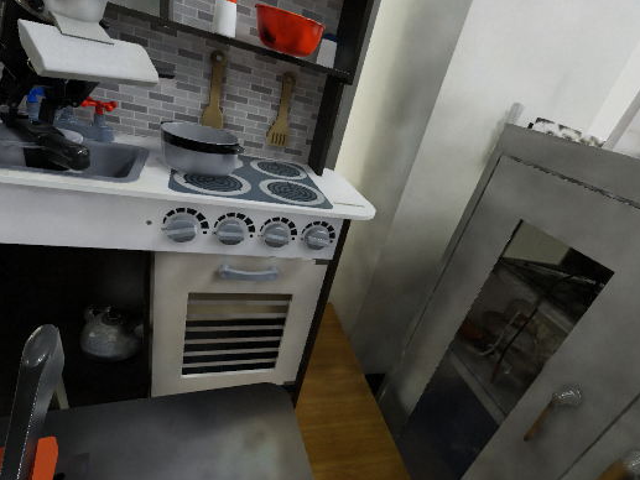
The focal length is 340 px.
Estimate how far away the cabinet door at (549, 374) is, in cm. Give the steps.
Actual size ≈ 43.8 cm
Opposite edges: (424, 312), (624, 411)
Size in the image = √((624 − 424)² + (411 − 312)²) = 223 px
Depth = focal length × actual size / size in the image = 340 × 43.8 / 223 = 66.8 cm
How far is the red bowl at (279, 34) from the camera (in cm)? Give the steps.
Actual size ≈ 9.9 cm
Opposite edges: (256, 23), (317, 42)
Size in the image = √((317 − 256)² + (42 − 23)²) = 64 px
Depth = focal length × actual size / size in the image = 340 × 9.9 / 64 = 52.6 cm
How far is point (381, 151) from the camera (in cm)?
97.7
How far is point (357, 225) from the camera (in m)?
1.088
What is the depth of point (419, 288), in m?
1.070
